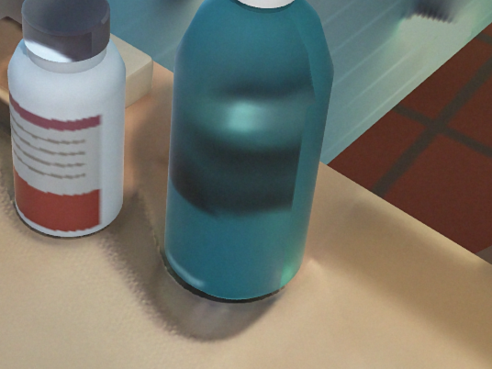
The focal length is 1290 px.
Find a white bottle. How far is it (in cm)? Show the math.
Location: (61, 132)
Opposite edges: (11, 137), (124, 137)
Span in pixels = 124 - 11 = 113 px
Physical span ≈ 5.8 cm
Distance = focal length * physical span / span in pixels = 1290 * 5.8 / 113 = 66.2 cm
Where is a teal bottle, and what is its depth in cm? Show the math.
Location: (248, 158)
Opposite edges: (169, 135), (321, 153)
Span in pixels = sqrt((321 - 169)^2 + (153 - 135)^2) = 153 px
Physical span ≈ 7.4 cm
Distance = focal length * physical span / span in pixels = 1290 * 7.4 / 153 = 62.4 cm
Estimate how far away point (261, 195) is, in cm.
62.1
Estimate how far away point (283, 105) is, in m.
0.586
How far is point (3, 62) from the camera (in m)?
0.748
